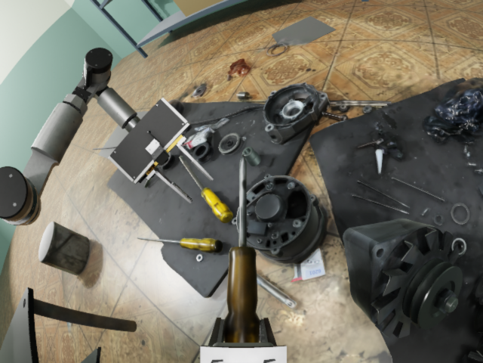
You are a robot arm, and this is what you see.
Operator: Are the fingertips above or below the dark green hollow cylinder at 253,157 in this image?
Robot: below
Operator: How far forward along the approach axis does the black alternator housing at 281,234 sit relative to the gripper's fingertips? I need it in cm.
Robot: roughly 15.4 centimetres
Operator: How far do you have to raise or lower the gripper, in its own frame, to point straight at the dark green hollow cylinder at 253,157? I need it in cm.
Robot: 18.7 centimetres up
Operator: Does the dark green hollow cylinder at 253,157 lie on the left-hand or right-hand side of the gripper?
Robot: right
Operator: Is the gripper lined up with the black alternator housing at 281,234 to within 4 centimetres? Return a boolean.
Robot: false
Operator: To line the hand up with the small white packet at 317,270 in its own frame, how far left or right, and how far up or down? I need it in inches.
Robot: 4.7 inches right; 0.6 inches down
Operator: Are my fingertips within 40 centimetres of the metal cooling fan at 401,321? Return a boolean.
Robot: true
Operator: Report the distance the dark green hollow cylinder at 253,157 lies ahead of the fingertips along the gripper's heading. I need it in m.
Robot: roughly 0.325 metres
